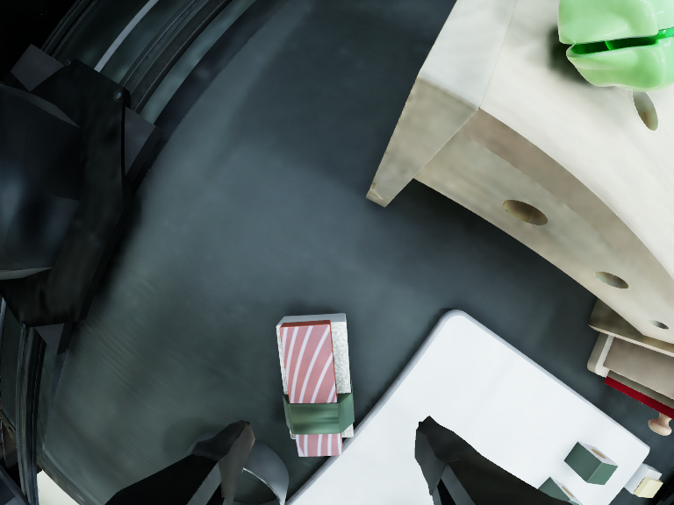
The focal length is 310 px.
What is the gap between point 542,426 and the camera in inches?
6.55

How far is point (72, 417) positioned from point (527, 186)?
355 millimetres

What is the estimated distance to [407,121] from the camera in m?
0.06

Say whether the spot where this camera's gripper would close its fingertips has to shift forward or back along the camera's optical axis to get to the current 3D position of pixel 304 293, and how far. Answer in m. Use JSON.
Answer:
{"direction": "forward", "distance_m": 0.067}

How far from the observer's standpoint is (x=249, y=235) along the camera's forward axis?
173 mm

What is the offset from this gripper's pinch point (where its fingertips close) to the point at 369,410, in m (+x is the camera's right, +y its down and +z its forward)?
(0.023, 0.031, 0.068)

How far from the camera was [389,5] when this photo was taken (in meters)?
0.17

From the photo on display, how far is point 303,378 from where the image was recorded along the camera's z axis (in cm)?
14.2

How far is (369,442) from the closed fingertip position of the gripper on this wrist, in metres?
0.08

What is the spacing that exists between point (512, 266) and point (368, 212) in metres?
0.10

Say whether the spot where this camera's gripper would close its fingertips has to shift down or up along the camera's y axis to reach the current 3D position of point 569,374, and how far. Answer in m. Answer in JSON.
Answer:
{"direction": "down", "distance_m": 0.025}

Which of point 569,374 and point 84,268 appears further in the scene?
point 569,374

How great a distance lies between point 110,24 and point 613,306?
430 mm

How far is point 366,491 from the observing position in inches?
6.60

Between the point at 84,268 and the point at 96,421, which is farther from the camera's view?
the point at 96,421

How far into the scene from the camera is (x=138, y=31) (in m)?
0.17

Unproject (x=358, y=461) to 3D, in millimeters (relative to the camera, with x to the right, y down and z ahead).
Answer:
(14, 136, 167)

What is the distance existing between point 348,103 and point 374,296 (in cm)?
11.6

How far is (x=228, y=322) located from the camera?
0.17 meters

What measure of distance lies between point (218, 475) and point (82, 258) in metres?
0.16

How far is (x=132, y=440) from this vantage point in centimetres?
17.7

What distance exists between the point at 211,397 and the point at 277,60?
22.6 cm

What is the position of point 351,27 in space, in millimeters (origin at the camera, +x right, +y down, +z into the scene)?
(10, -154, 171)

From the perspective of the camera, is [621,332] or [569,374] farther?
[569,374]

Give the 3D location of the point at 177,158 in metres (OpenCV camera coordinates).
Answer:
(-0.102, -0.060, 0.172)
